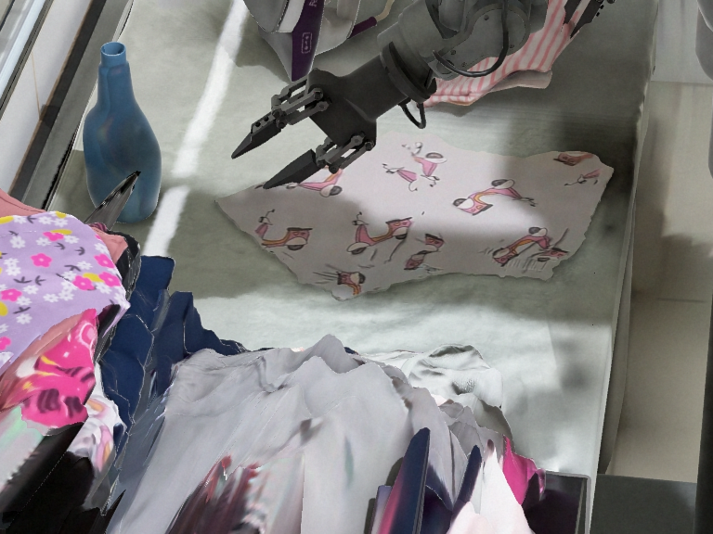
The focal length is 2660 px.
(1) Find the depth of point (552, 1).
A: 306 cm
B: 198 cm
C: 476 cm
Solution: A
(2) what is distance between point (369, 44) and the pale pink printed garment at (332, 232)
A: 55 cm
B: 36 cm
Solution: B
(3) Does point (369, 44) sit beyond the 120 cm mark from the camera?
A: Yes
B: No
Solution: A
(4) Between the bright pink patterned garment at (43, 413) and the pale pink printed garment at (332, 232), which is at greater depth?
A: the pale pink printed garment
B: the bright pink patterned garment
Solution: A
